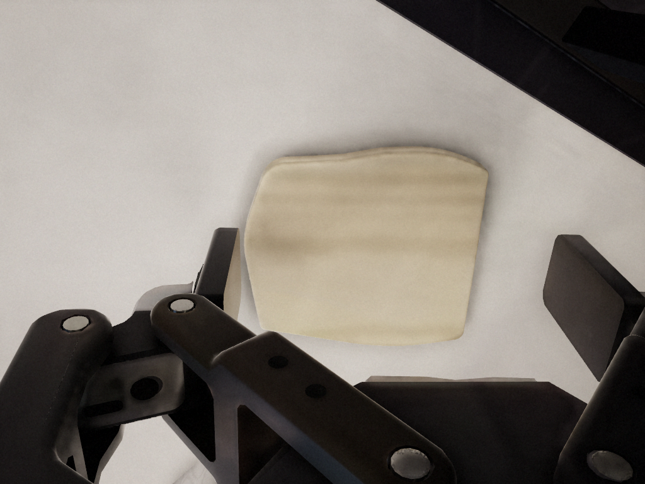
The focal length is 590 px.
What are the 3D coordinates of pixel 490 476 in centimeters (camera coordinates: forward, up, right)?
(8.0, -3.2, 2.3)

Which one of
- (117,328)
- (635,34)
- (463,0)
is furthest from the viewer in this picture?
(463,0)

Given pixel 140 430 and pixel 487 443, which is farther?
pixel 140 430

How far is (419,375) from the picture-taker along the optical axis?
206mm

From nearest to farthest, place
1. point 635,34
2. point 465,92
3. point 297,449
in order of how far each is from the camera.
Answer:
point 297,449 < point 465,92 < point 635,34

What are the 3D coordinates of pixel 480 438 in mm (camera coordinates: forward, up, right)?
(87, -29, 23)

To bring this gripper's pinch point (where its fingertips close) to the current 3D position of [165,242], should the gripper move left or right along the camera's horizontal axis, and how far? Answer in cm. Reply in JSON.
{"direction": "left", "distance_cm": 6.7}

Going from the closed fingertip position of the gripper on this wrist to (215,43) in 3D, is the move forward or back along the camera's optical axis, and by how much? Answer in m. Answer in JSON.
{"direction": "back", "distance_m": 0.018}

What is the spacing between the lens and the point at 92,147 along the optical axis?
164mm

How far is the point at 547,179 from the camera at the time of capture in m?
0.18

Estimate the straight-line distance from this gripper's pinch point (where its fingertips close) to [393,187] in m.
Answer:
0.02

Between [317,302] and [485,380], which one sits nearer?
[485,380]

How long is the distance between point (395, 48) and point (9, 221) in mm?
121

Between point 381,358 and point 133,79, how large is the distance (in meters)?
0.12

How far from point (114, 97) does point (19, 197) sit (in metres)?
0.04

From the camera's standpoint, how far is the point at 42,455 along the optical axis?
0.256 feet

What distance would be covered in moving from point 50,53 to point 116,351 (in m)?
0.09

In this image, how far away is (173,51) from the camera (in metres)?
0.15

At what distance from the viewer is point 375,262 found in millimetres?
177

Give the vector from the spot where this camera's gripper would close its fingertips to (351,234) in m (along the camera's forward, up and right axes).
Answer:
(0.000, 0.002, -0.011)

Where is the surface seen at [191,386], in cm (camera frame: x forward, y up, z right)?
(11.5, -2.8, -2.6)

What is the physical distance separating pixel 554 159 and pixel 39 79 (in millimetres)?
146

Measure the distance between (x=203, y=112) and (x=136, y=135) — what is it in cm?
2.0

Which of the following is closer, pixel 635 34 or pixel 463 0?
pixel 635 34

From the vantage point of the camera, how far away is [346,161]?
0.16m

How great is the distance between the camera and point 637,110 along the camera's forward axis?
945mm

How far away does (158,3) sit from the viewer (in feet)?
0.49
